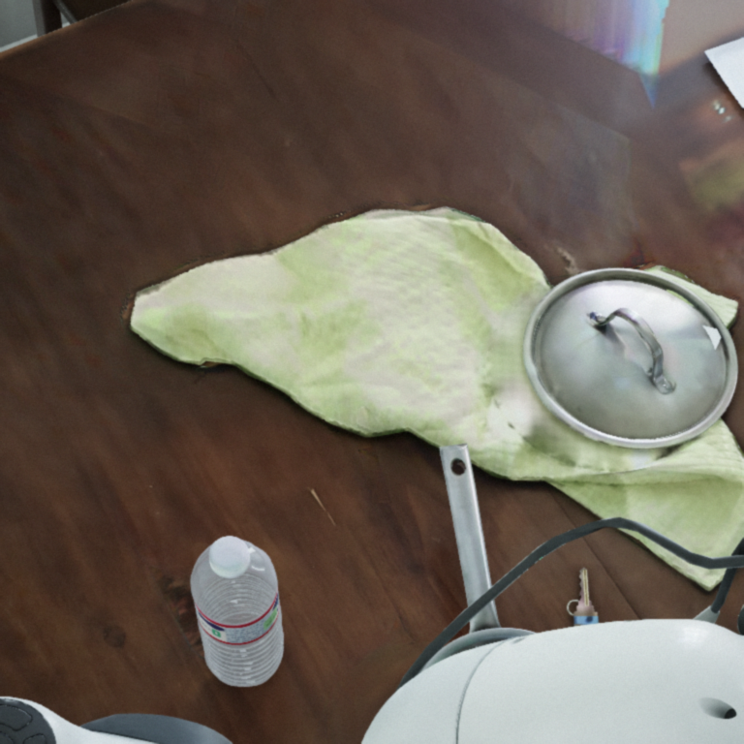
### What's the actual width of the steel pot lid? Report lengths in feet.
Approximately 0.6 feet.

### Now find how far the steel pot at pixel (472, 558) is from the clear water bottle at pixel (251, 635). Report lengths in feet.
Approximately 0.6 feet.

### How far off is the clear water bottle at pixel (251, 635) from whoever took this picture? Report lengths in feet.
Approximately 4.0 feet.

### Distance, the steel pot lid at pixel (638, 375) to the yellow green towel at pixel (439, 348)? Report lengths in feet.
Approximately 0.6 feet.

